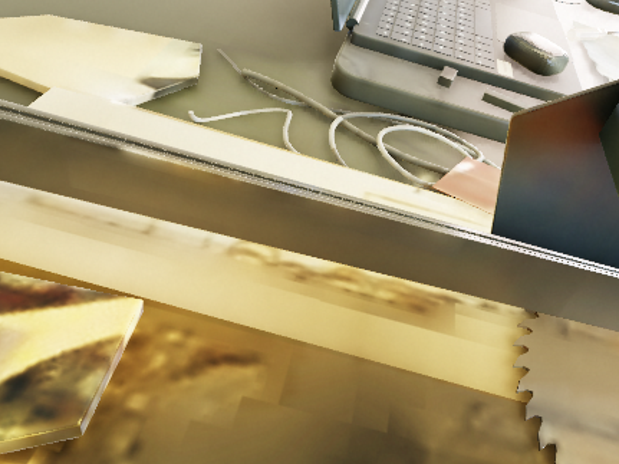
**Question:** Depth-wise, the reddish-brown sandpaper sheet near column 478, row 175 or the surface at column 106, row 318: which comes first?
A: the surface at column 106, row 318 B: the reddish-brown sandpaper sheet near column 478, row 175
**Answer:** A

**Question:** How much depth separates the surface at column 555, row 242 from the surface at column 122, row 91?
A: 5.1 inches B: 3.3 inches
**Answer:** A

**Question:** Of the surface at column 204, row 137 and the surface at column 122, row 443, which lies nearer to the camera?
A: the surface at column 204, row 137 B: the surface at column 122, row 443
**Answer:** B

